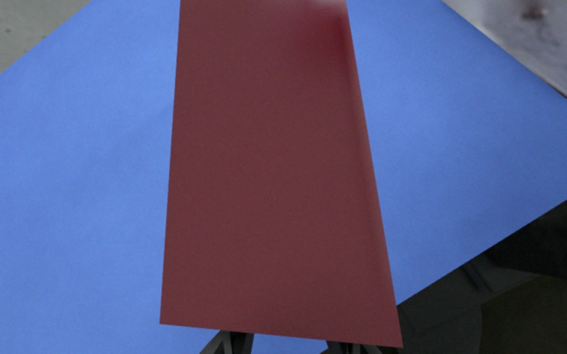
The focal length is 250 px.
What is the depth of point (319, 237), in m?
0.090
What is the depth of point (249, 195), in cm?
10.1
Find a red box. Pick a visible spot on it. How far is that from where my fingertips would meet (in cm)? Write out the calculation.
Where the fingertips would meet: at (288, 309), depth ≈ 12.0 cm
Red box: at (280, 97), depth ≈ 10.8 cm
Ahead = object depth − fingertip depth = 10.8 − 12.0 = -1.2 cm
Right of the fingertips ≈ -0.4 cm
Down from the fingertips ≈ -10.0 cm
Total distance = √(ahead² + right² + down²) = √((-1.2)² + (-0.4)² + (-10.0)²) = 10.1 cm
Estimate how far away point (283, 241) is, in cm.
9.3
